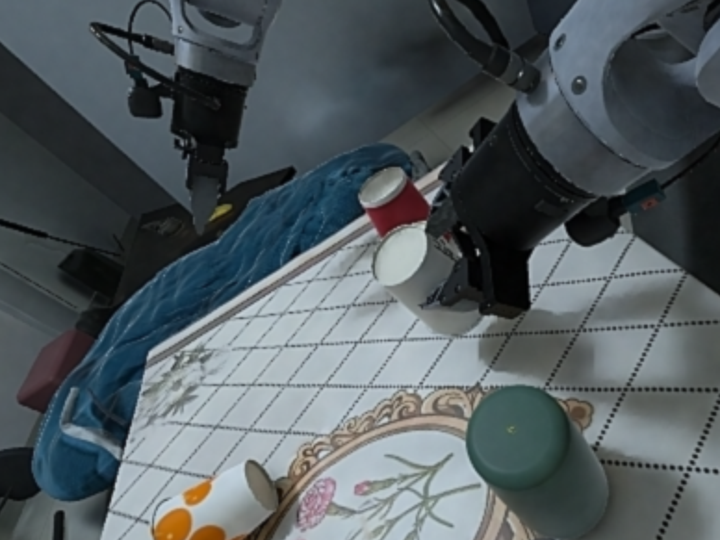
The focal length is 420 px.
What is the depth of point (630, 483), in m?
0.294
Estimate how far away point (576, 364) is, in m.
0.366
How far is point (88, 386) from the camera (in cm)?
151.6
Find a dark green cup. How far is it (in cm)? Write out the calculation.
Location: (559, 501)
Endpoints: (498, 497), (578, 428)
Size in pixels = sqrt((578 - 498)^2 + (497 - 428)^2) = 106 px
True size ≈ 6.0 cm
Depth = focal length * true size / size in pixels = 420 * 6.0 / 106 = 23.8 cm
